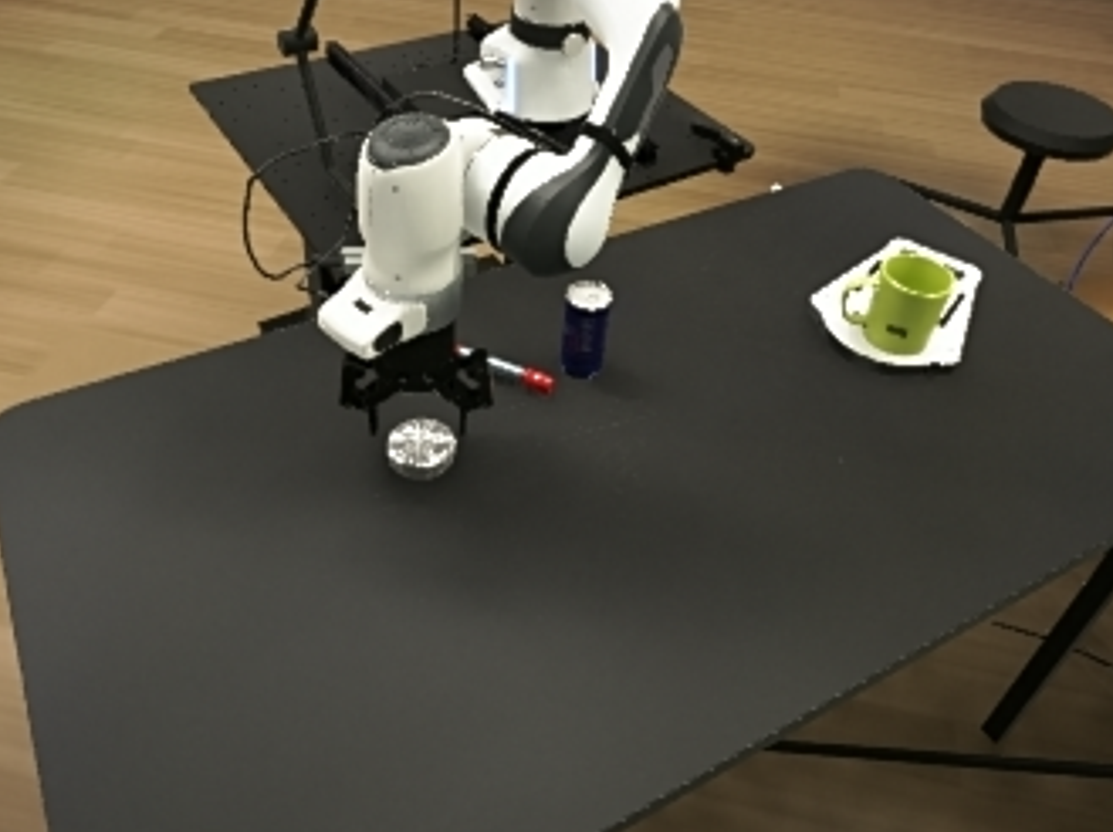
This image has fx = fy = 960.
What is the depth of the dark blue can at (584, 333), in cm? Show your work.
Real size ~ 11.6 cm
Endpoints: (580, 378), (590, 281)
Size in pixels = sqrt((590 - 580)**2 + (378 - 281)**2) = 98 px
Depth = focal length * real size / size in pixels = 960 * 11.6 / 98 = 113.6 cm
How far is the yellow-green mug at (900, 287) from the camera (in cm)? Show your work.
Real size ~ 12.2 cm
Endpoints: (872, 344), (917, 253)
Size in pixels = sqrt((917 - 872)**2 + (344 - 253)**2) = 102 px
Depth = focal length * real size / size in pixels = 960 * 12.2 / 102 = 114.8 cm
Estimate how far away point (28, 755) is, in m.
1.451
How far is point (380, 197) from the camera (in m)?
0.764
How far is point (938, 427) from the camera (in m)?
1.096
